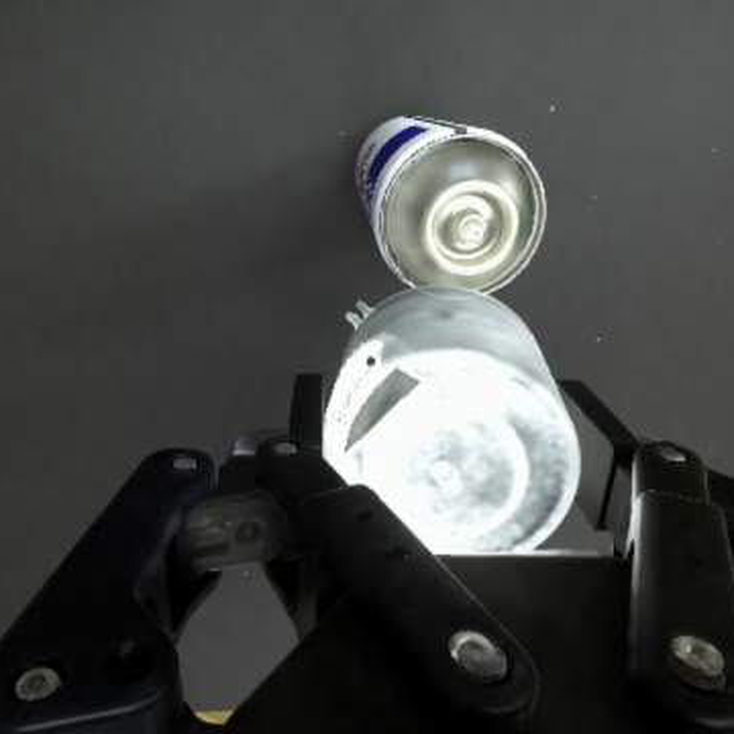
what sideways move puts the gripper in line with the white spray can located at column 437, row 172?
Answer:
0.3 in right.
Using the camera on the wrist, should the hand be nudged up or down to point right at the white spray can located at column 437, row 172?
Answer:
Up.
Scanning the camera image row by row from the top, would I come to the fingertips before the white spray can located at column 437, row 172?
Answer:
No.
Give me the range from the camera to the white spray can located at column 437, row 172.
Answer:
8.0 in.
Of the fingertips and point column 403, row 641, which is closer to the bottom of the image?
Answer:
Point column 403, row 641.
